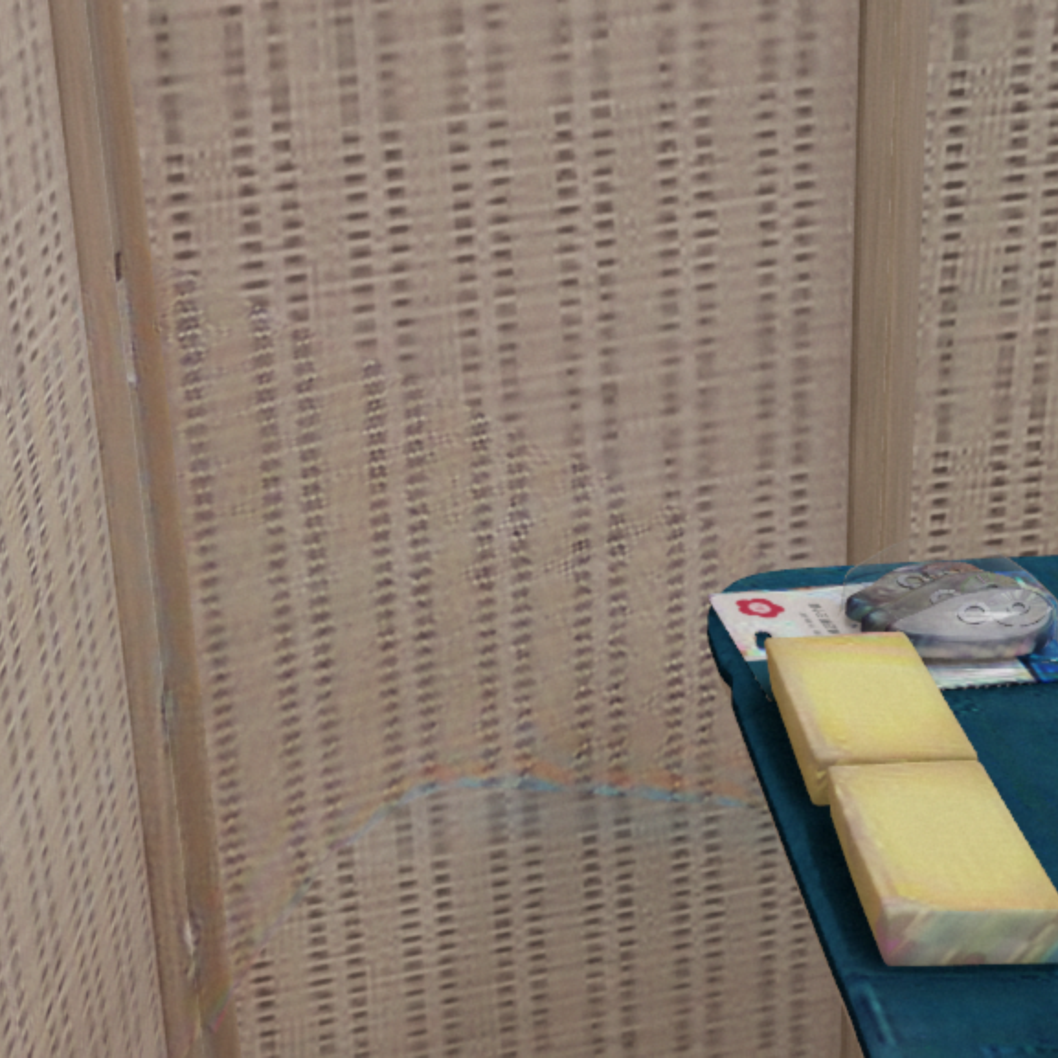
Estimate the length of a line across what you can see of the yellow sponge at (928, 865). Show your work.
Physical size ≈ 7.3 cm
Opposite edges: (848, 869), (1037, 860)
Size in the image = √((1037 - 848)² + (869 - 860)²) = 189 px
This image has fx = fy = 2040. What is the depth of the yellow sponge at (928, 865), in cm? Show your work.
Depth = focal length × physical size / size in the image = 2040 × 7.3 / 189 = 78.8 cm
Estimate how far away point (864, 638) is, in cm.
97.7
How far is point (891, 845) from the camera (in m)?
0.81
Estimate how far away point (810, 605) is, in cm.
107.3
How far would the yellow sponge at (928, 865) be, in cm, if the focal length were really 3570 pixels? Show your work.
Depth = focal length × physical size / size in the image = 3570 × 7.3 / 189 = 137.9 cm
